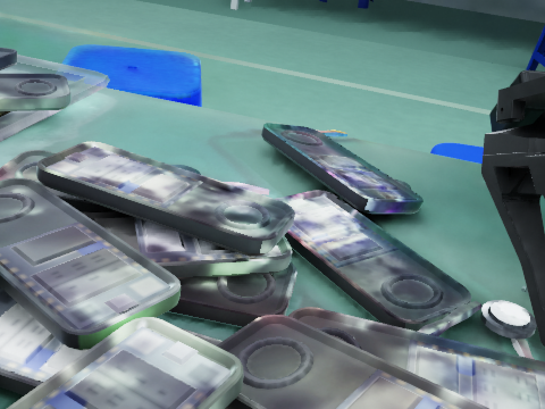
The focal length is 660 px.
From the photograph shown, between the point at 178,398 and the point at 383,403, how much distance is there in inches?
2.44

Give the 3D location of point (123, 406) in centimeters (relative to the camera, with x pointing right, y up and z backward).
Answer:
(-4.2, -5.7, -18.7)

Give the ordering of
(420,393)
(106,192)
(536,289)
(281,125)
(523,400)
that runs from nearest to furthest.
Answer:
(420,393) < (523,400) < (536,289) < (106,192) < (281,125)

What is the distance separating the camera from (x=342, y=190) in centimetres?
35.2

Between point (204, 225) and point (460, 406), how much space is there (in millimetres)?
121

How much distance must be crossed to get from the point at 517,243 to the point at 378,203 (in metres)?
0.090

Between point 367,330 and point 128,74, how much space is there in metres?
1.148

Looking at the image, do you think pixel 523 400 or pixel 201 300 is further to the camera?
pixel 201 300

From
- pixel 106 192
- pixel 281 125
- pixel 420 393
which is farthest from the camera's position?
pixel 281 125

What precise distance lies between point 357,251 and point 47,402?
6.36 inches

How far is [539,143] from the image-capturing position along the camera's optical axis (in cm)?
23.5

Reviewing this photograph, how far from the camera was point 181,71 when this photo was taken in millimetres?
1375

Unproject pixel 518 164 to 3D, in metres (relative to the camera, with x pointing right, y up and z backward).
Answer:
(0.091, 0.015, -0.243)

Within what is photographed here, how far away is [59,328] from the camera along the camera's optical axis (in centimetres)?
21.1

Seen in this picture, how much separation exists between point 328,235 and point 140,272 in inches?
4.26

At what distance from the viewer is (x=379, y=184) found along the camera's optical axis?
1.206 feet

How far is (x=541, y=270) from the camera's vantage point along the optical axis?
25.8cm

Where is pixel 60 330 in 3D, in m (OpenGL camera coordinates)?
(-0.068, -0.040, -0.211)

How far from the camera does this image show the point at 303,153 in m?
0.380

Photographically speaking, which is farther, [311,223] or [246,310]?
[311,223]

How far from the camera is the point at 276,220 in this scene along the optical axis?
289 mm

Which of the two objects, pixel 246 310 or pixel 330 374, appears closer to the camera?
pixel 330 374

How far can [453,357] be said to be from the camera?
0.248 meters
